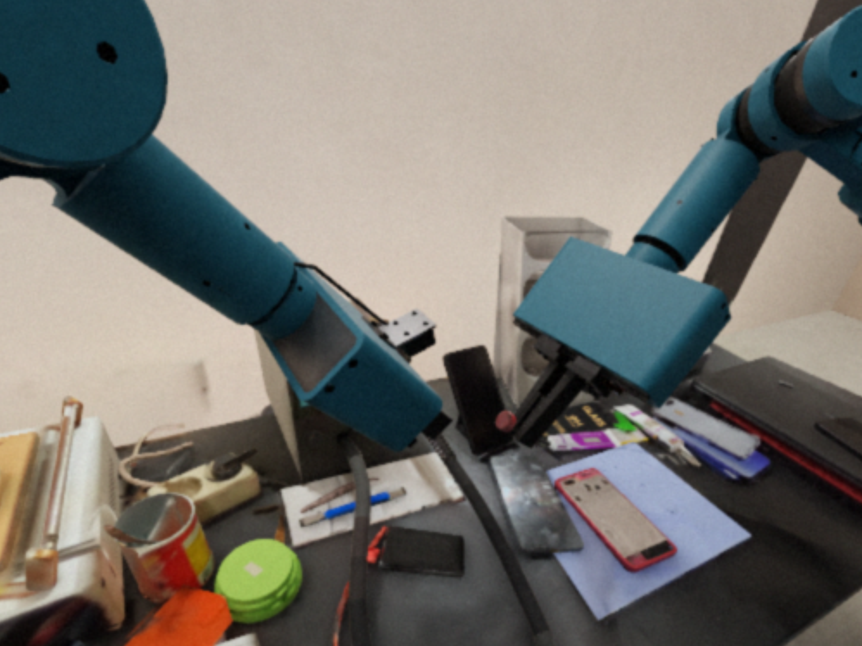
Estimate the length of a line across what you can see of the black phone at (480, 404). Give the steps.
Actual size: about 15.2 cm
Edge pixels: (463, 349), (494, 448)
Size in pixels = sqrt((494 - 463)^2 + (448 - 349)^2) = 104 px
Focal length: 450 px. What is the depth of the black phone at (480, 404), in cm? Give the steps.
Distance = focal length * actual size / size in pixels = 450 * 15.2 / 104 = 65.8 cm
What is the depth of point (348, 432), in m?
0.581
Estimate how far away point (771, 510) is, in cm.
60.6
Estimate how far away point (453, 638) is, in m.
0.438
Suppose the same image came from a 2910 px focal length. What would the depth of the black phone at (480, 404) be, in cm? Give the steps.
Distance = focal length * actual size / size in pixels = 2910 * 15.2 / 104 = 425.3 cm
